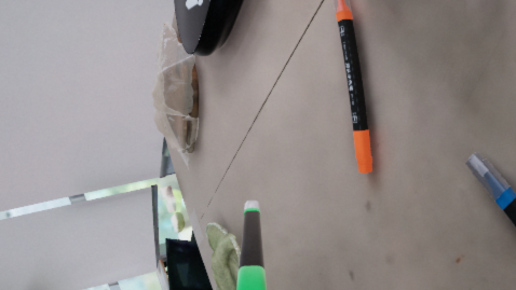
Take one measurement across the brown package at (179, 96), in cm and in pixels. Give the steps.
Actual span ~ 8.4 cm
Endpoints: (152, 96), (198, 96)
Span in the image = 198 - 152 = 46 px
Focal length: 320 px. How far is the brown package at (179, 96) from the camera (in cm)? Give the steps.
Distance from the camera = focal length * actual span / span in the image = 320 * 8.4 / 46 = 58.4 cm
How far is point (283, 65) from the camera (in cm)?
32.0
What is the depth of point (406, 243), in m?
0.219
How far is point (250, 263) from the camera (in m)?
0.119
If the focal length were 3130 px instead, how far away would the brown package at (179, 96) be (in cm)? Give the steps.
Distance from the camera = focal length * actual span / span in the image = 3130 * 8.4 / 46 = 571.6 cm
